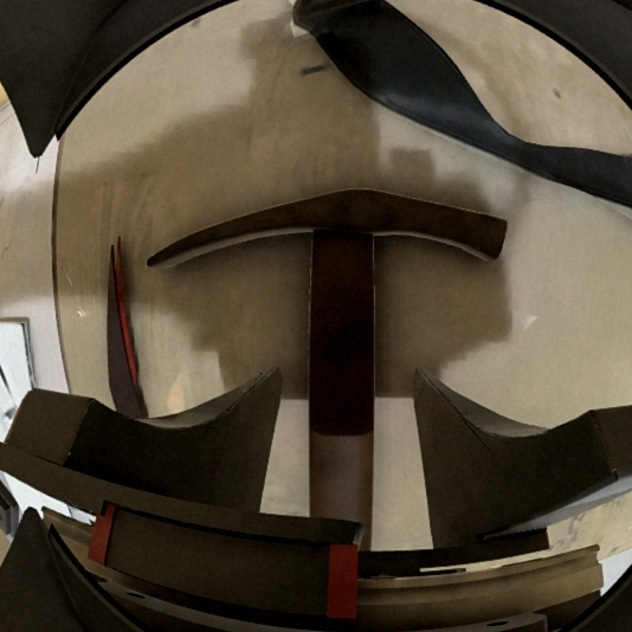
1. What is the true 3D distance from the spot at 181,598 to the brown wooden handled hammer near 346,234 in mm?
133mm.
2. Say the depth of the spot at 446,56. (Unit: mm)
134mm.
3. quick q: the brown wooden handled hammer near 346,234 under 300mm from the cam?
Yes.
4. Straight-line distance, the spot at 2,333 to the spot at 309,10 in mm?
308mm.
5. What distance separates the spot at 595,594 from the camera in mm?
20mm.
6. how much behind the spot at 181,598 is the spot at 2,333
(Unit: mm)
160mm.
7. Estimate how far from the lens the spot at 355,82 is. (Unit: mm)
143mm.
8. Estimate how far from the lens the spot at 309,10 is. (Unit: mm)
131mm.
